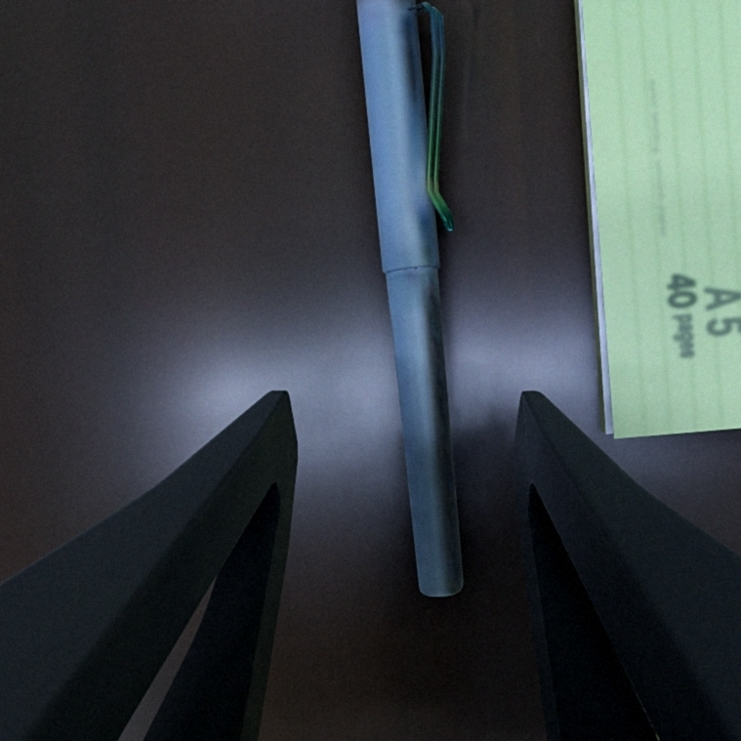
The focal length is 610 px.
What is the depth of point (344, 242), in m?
0.152
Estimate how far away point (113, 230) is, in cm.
15.7
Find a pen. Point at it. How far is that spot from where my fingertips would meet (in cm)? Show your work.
Where the fingertips would meet: at (405, 419), depth ≈ 10.2 cm
Pen: at (418, 415), depth ≈ 14.0 cm
Forward = object depth - fingertip depth = 14.0 - 10.2 = 3.8 cm
Right of the fingertips ≈ 0.2 cm
Down from the fingertips ≈ 0.2 cm
Total distance = sqrt(forward^2 + right^2 + down^2) = sqrt(3.8^2 + 0.2^2 + 0.2^2) = 3.8 cm
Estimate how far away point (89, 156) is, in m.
0.156
